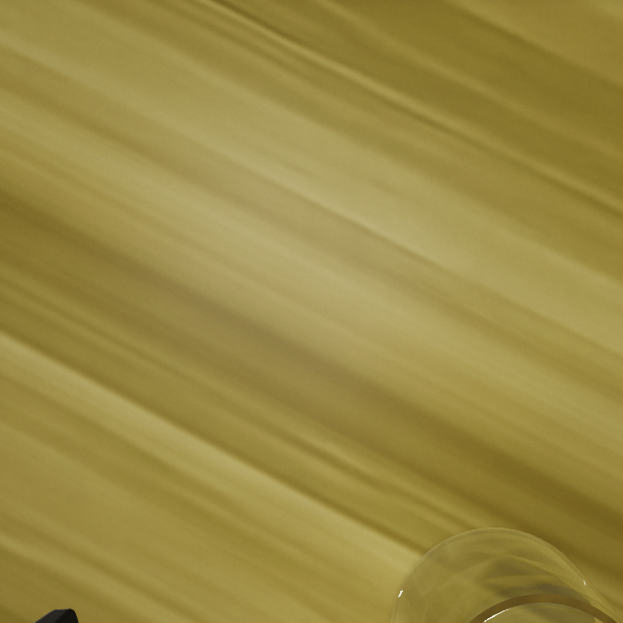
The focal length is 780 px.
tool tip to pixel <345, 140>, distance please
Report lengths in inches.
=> 8.2
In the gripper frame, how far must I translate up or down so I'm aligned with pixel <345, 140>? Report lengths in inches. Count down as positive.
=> -1.4
